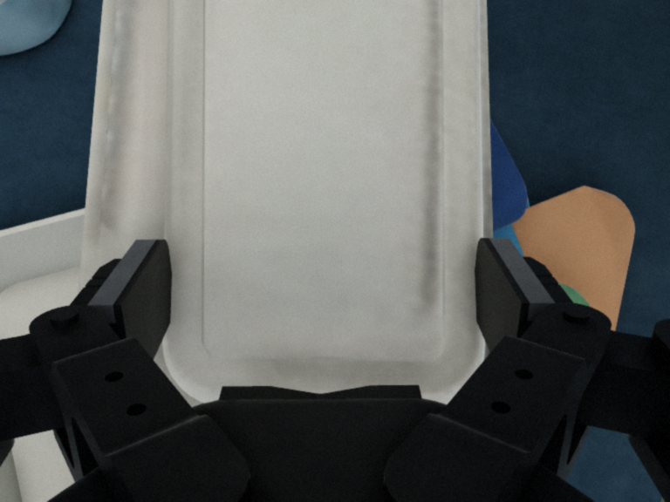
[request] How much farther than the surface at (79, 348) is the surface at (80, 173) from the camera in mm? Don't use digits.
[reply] one hundred eighty-five millimetres
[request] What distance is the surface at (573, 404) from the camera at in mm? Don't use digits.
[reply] ninety millimetres
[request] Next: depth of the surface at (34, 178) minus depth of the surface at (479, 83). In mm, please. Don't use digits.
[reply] one hundred eleven millimetres
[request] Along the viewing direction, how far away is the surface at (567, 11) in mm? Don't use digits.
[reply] three hundred nine millimetres
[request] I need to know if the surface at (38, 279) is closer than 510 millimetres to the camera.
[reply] yes
